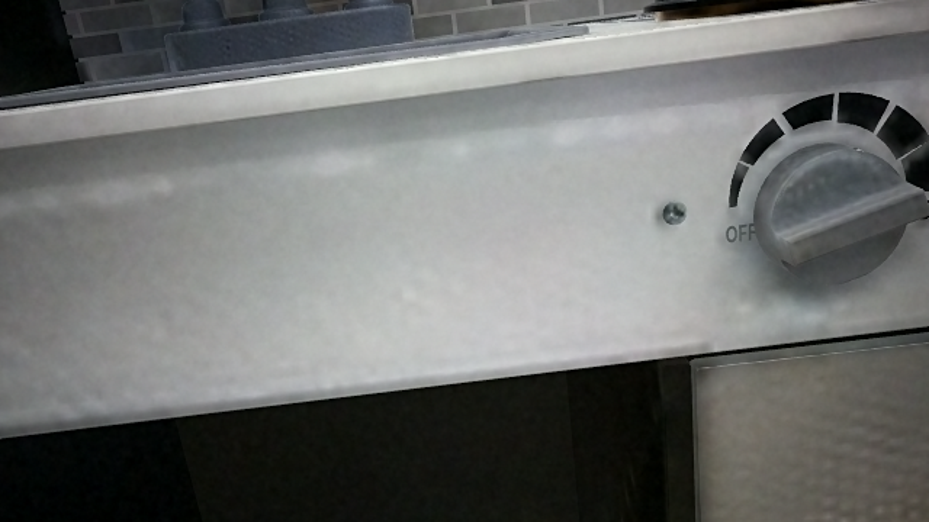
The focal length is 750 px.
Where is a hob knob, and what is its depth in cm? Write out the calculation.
Location: (842, 212)
Edges: (779, 266), (882, 159)
Apparent size = √((882 − 779)² + (266 − 159)²) = 149 px
Actual size ≈ 4.0 cm
Distance from the camera = focal length × actual size / apparent size = 750 × 4.0 / 149 = 20.1 cm
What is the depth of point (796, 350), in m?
0.248
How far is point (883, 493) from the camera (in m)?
0.259
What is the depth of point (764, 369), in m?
0.244
